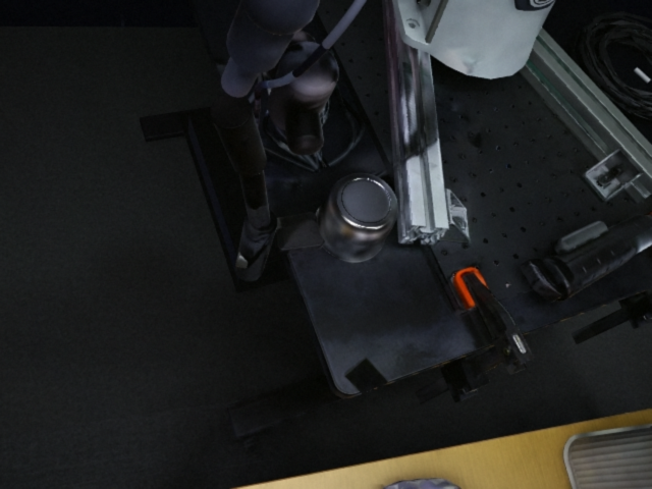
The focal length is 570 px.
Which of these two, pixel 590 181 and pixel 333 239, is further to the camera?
pixel 590 181

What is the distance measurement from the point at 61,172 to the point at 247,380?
0.705 m

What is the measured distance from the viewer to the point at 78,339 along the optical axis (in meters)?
1.264

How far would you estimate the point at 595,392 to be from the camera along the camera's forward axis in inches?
59.04

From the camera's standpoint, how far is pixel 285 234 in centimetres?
54.3

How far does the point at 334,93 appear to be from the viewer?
0.629 m

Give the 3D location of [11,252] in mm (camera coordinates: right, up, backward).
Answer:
(-731, -18, -1314)

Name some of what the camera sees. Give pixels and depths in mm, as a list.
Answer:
- steel cup [349, 232]: 515 mm

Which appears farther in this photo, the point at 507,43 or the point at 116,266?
the point at 116,266

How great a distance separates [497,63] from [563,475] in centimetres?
45.4

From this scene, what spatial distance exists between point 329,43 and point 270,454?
1.143 m

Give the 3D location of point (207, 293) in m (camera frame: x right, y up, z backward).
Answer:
(-0.289, -0.120, -1.377)

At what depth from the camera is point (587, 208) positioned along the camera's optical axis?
2.111 feet

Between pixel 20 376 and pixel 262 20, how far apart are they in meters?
1.212

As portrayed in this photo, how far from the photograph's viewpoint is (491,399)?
1424 millimetres

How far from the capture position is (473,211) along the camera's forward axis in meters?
0.604

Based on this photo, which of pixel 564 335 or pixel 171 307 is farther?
pixel 564 335

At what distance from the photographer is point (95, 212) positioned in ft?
4.603
